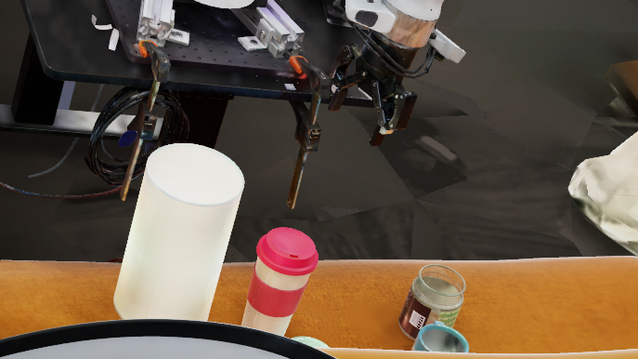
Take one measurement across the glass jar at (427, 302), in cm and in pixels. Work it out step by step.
Real size: about 8.6 cm
Opposite edges: (407, 294), (457, 314)
Apparent size = sqrt((457 - 407)^2 + (314 - 294)^2) = 54 px
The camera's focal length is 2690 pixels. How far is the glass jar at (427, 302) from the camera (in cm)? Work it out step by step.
Distance = focal length * real size / apparent size = 2690 * 8.6 / 54 = 428.4 cm
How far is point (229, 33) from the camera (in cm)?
426.8
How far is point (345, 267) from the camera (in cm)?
444.1
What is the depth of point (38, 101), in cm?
516.0
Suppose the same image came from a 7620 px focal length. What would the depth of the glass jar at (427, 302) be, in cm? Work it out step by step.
Distance = focal length * real size / apparent size = 7620 * 8.6 / 54 = 1213.6 cm
